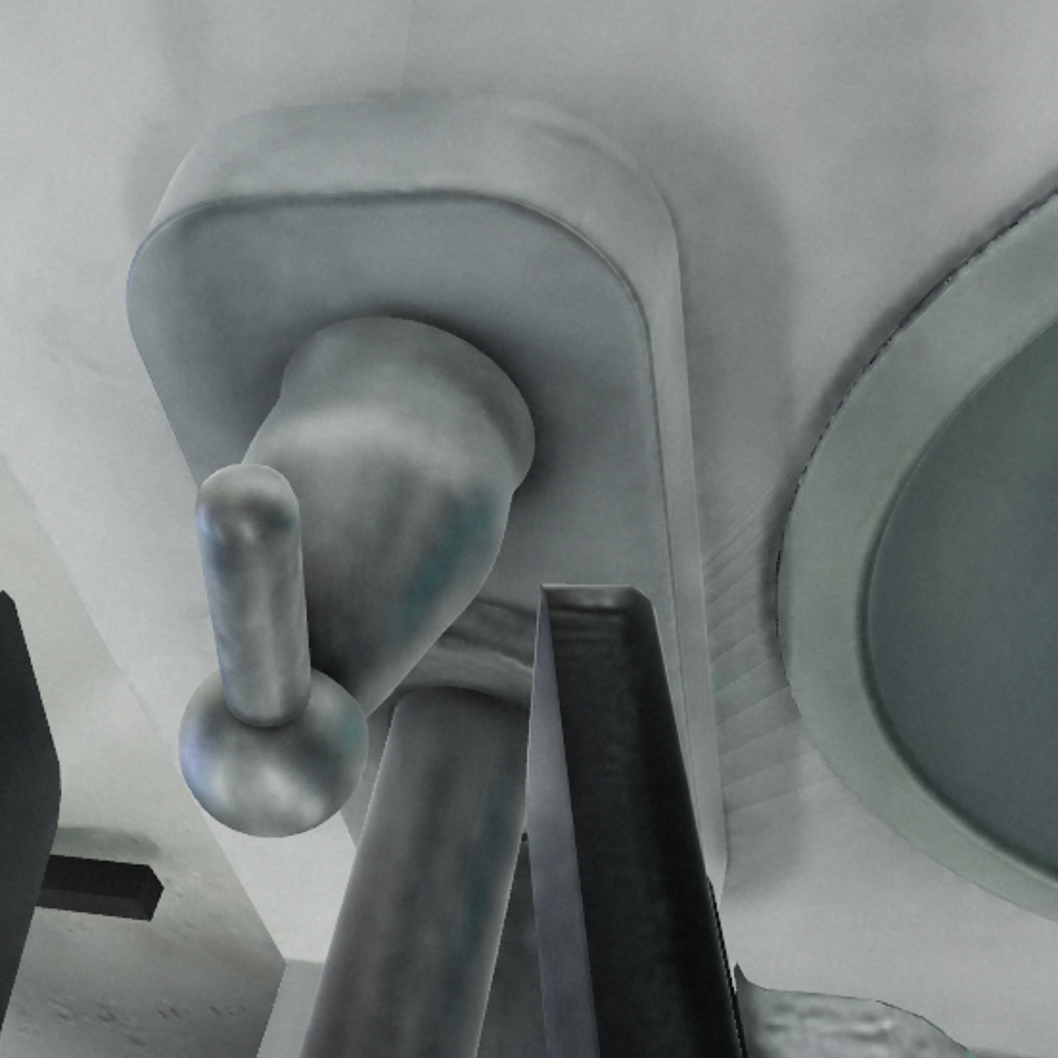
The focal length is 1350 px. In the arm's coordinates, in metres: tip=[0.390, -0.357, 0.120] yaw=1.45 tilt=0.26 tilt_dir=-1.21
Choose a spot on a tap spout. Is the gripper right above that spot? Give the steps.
Tap spout: at (409, 1022)
Where the gripper would land: (460, 205)
Gap right in the picture ≈ 0.007 m (measured parallel to the ground, though from here the point appears left of the landing spot)
Gap up in the picture ≈ -0.068 m
Picture right, in the arm's axes = (cos(yaw), sin(yaw)) = (cos(1.45), sin(1.45)) = (0.121, 0.993)
Picture up, in the arm's axes = (-sin(yaw), cos(yaw)) = (-0.993, 0.121)
Move = gap right × picture right + gap up × picture up = 0.007 × (0.121, 0.993) + (-0.068) × (-0.993, 0.121) = (0.068, -0.001) m
New position = tip + move = (0.390, -0.357) + (0.068, -0.001) = (0.458, -0.358) m
Distance to move = √(0.068² + (-0.001)²) = 0.068 m
Lined up (within 0.02 m)? 0.068 ≥ 0.02, so no
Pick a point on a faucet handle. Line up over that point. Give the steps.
Faucet handle: at (370, 451)
Where the gripper would land: (460, 205)
Gap right in the picture ≈ -0.004 m
Gap up in the picture ≈ -0.015 m
Picture right, in the arm's axes = (cos(yaw), sin(yaw)) = (cos(1.45), sin(1.45)) = (0.121, 0.993)
Picture up, in the arm's axes = (-sin(yaw), cos(yaw)) = (-0.993, 0.121)
Move = gap right × picture right + gap up × picture up = -0.004 × (0.121, 0.993) + (-0.015) × (-0.993, 0.121) = (0.014, -0.006) m
New position = tip + move = (0.390, -0.357) + (0.014, -0.006) = (0.404, -0.363) m
Distance to move = √(0.014² + (-0.006)²) = 0.015 m
Lined up already (within 0.02 m)? 0.015 < 0.02, so yes
